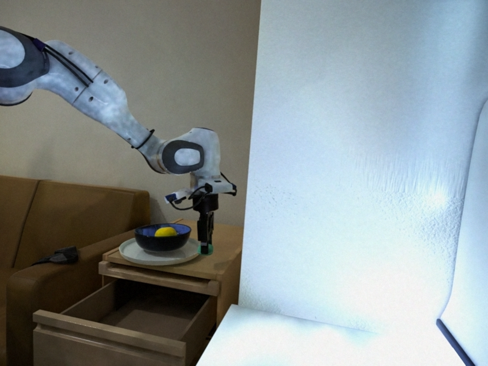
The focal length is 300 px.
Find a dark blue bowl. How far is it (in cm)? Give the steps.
Pixel: (166, 245)
Endpoints: (134, 238), (189, 238)
Apparent size = 189 - 134 = 55 px
Actual size ≈ 16.7 cm
Distance = focal length · actual size / apparent size = 300 · 16.7 / 55 = 91.1 cm
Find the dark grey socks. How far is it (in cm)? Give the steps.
Pixel: (59, 256)
Endpoints: (38, 260), (77, 253)
Apparent size = √((77 - 38)² + (260 - 253)²) = 40 px
Actual size ≈ 12.7 cm
Distance = focal length · actual size / apparent size = 300 · 12.7 / 40 = 95.2 cm
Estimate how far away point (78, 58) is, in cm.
62.0
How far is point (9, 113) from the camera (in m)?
1.693
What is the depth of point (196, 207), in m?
0.835
